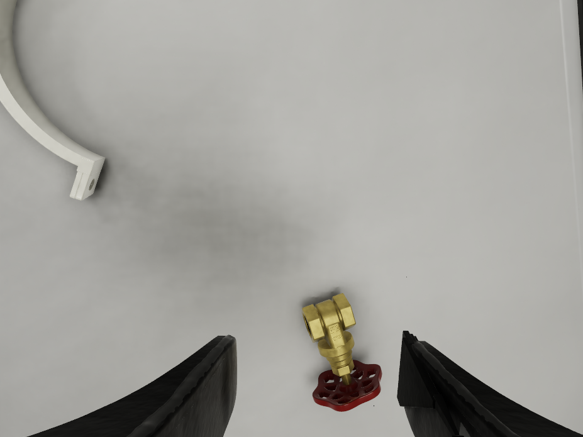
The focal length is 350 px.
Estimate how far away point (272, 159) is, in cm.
21.4
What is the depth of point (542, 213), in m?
0.294
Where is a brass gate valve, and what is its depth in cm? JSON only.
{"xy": [351, 390], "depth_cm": 24.2}
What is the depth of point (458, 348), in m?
0.309
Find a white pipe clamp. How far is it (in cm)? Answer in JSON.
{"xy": [15, 87], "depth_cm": 15.8}
